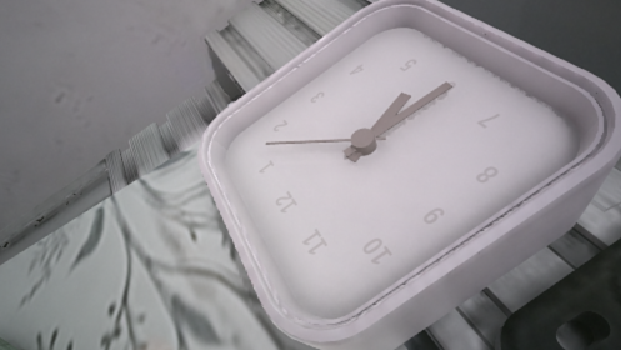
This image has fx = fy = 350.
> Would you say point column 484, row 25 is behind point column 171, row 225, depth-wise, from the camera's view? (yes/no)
no
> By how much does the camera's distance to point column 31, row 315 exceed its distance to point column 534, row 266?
Close to 43 mm.
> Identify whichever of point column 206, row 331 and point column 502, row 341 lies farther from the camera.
The more distant is point column 206, row 331.
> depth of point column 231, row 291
It's 119 mm away.
